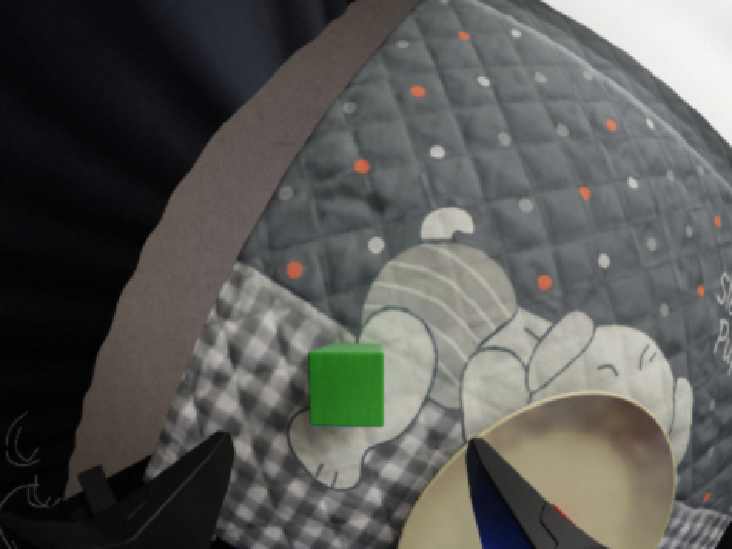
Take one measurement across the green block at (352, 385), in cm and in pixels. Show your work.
Real span ≈ 2.8 cm
Endpoints: (308, 385), (383, 385)
Apparent span = 383 − 308 = 75 px
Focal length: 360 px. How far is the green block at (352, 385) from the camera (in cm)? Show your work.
Distance from the camera = focal length × real span / apparent span = 360 × 2.8 / 75 = 13.4 cm
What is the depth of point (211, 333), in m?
0.192
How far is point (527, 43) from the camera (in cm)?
20.8
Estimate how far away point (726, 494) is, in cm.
18.2
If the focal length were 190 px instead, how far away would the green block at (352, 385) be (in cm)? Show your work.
Distance from the camera = focal length × real span / apparent span = 190 × 2.8 / 75 = 7.1 cm
